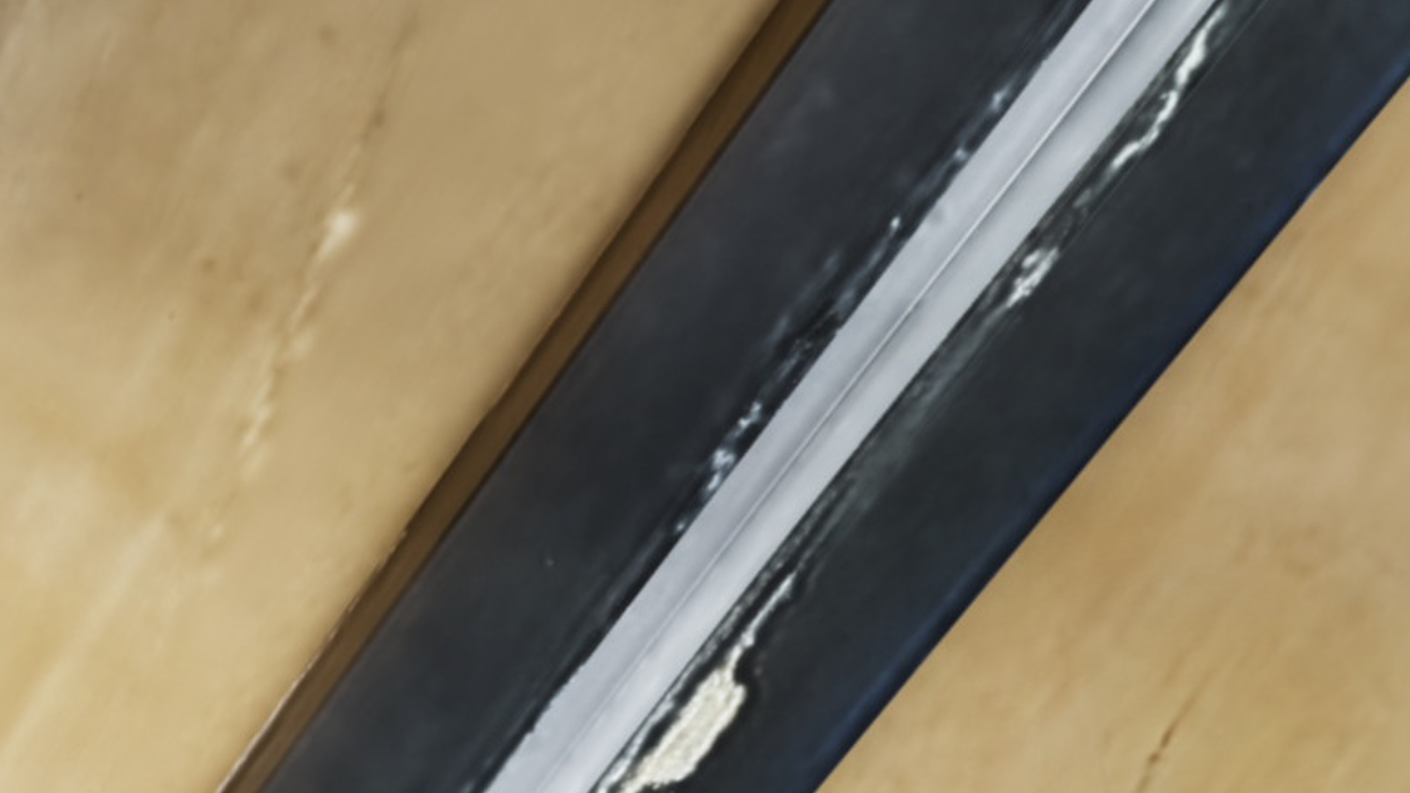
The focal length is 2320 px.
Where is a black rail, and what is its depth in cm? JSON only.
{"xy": [755, 401], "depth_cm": 30.4}
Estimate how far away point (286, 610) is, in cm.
33.2
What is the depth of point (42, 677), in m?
0.334
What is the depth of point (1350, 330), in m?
0.322
